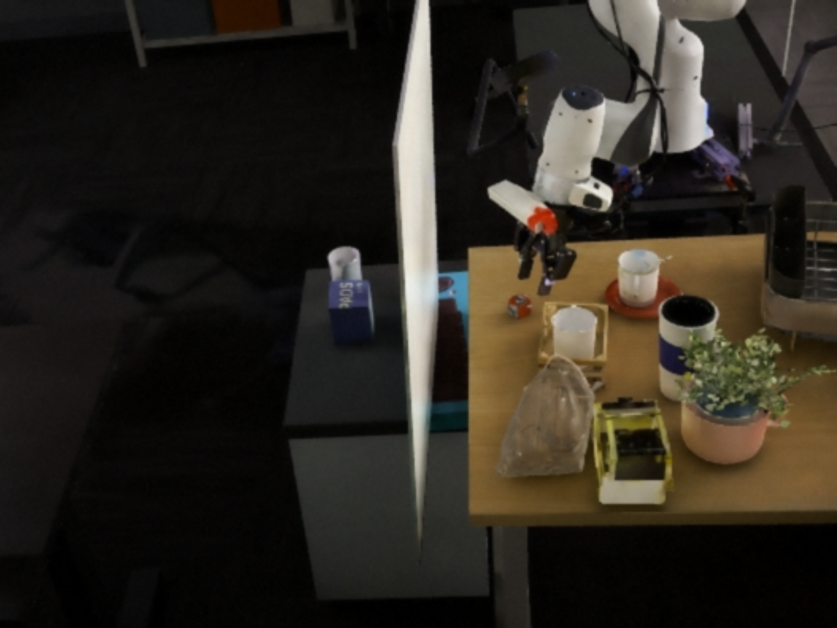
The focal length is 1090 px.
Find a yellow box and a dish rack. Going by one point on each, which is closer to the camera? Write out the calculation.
Yellow box: pixel (629, 449), depth ≈ 155.8 cm
Dish rack: pixel (821, 315), depth ≈ 176.5 cm
Compare the depths: 155.8 < 176.5
Closer to the camera: yellow box
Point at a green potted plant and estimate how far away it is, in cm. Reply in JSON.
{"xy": [713, 393], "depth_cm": 166.3}
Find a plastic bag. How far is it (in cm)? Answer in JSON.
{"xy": [556, 441], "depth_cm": 161.6}
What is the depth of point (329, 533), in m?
2.34
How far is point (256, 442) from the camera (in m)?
2.97
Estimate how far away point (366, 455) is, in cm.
220.1
